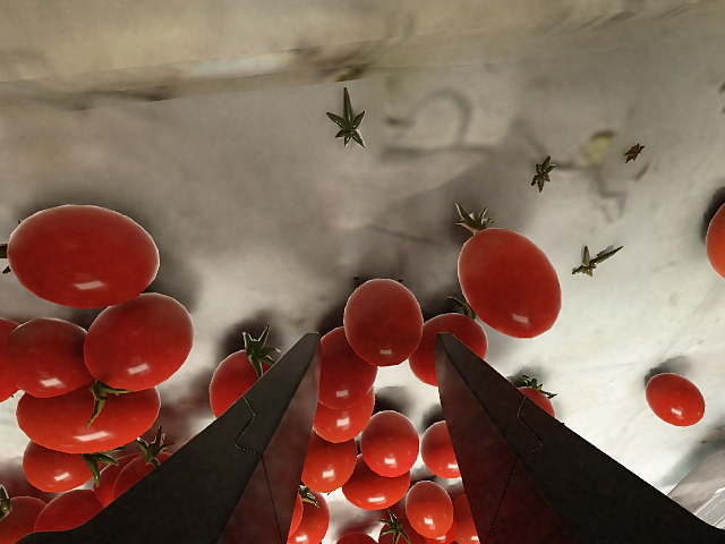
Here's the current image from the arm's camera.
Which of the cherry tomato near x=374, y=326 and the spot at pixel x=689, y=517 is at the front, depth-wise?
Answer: The spot at pixel x=689, y=517.
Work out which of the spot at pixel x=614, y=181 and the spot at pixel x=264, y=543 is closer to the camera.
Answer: The spot at pixel x=264, y=543.
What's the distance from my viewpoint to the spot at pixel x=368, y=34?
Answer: About 9.0 centimetres.
